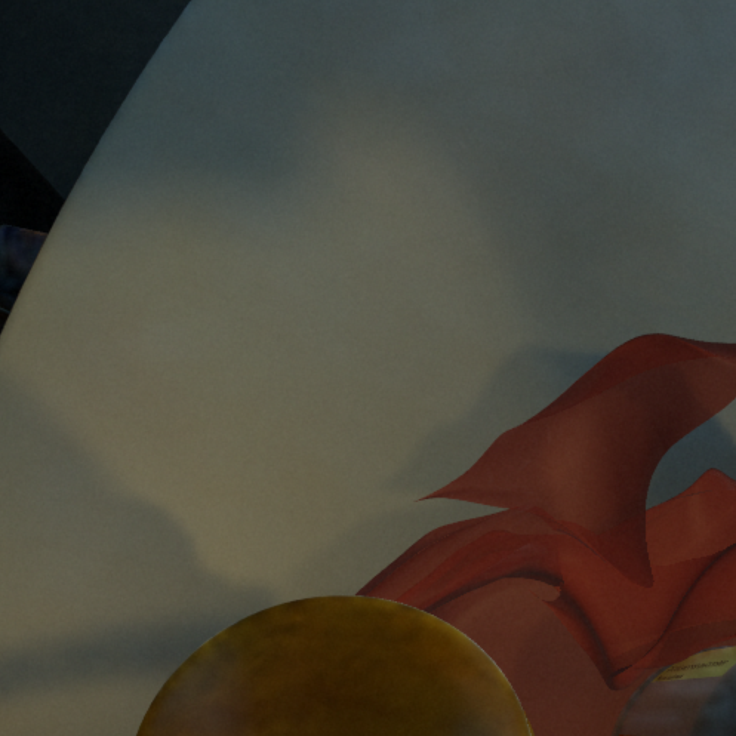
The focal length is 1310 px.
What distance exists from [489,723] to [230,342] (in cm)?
20.2

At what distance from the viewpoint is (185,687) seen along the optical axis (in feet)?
0.425

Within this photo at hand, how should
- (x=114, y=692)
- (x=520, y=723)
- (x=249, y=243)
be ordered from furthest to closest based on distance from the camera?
(x=249, y=243), (x=114, y=692), (x=520, y=723)

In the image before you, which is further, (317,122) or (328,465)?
(317,122)

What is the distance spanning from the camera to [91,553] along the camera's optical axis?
30.8cm

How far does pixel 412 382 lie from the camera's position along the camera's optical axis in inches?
12.27

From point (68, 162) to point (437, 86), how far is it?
4.047 feet

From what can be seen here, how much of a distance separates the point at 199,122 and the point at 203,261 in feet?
0.122

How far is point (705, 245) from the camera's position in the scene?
0.314m

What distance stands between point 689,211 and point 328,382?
0.319ft

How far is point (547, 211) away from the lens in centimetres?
31.9

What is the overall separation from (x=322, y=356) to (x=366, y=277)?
22 millimetres

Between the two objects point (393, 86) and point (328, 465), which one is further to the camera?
point (393, 86)

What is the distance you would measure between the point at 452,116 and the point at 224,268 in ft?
0.225

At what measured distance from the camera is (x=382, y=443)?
1.013 feet

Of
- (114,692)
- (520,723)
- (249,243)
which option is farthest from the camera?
(249,243)

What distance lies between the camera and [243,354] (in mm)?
317

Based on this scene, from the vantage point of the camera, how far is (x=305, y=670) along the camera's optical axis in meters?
0.129

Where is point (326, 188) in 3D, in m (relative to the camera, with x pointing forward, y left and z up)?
(0.325, 0.010, 0.044)

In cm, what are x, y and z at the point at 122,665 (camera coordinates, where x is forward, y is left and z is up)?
(30.1, 5.6, -6.8)

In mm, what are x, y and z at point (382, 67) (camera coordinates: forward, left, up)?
(332, -4, 76)

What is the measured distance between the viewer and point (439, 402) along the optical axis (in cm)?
31.0
